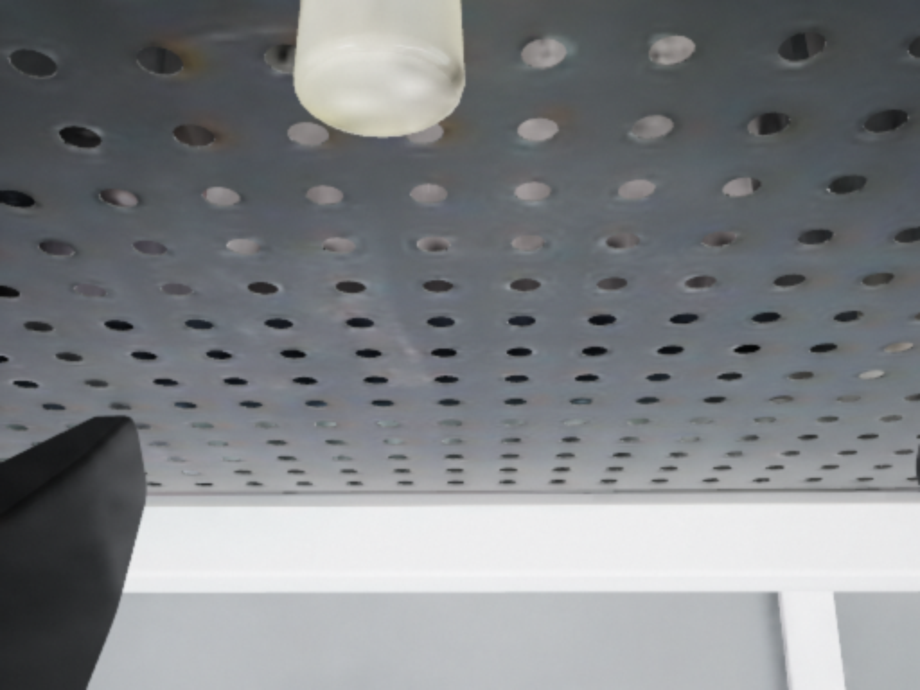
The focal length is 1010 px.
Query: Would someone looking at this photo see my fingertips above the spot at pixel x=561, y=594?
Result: yes
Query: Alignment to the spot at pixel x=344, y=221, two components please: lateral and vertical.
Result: 26 mm left, then 8 mm up
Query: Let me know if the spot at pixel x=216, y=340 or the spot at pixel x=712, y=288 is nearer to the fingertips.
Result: the spot at pixel x=712, y=288
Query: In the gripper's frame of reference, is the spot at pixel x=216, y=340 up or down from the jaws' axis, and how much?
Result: 28 mm down
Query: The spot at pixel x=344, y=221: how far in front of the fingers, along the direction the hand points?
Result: about 60 mm
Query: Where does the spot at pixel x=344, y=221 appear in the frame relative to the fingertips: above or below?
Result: above
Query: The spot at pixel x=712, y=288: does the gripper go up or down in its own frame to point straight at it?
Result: down
